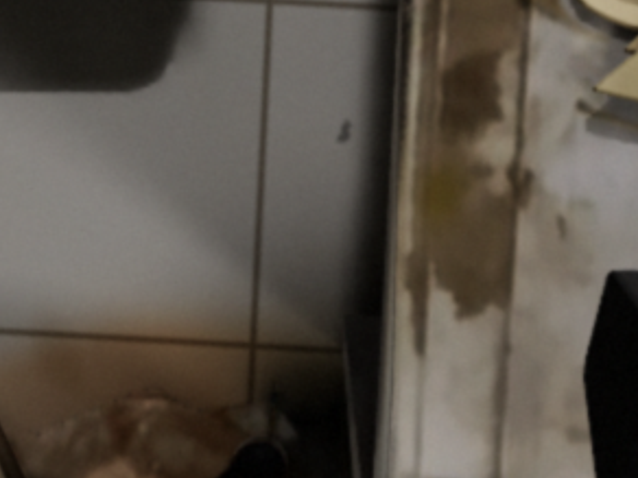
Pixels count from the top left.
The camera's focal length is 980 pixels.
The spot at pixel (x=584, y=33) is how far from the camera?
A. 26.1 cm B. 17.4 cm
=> A
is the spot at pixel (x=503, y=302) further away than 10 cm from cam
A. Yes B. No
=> A
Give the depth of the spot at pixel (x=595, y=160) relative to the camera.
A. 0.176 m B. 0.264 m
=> B
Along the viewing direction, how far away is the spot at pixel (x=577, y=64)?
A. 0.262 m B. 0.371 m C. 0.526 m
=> A
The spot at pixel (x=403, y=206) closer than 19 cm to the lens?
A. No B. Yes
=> A
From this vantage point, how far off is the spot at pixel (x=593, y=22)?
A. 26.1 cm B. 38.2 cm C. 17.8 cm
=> A
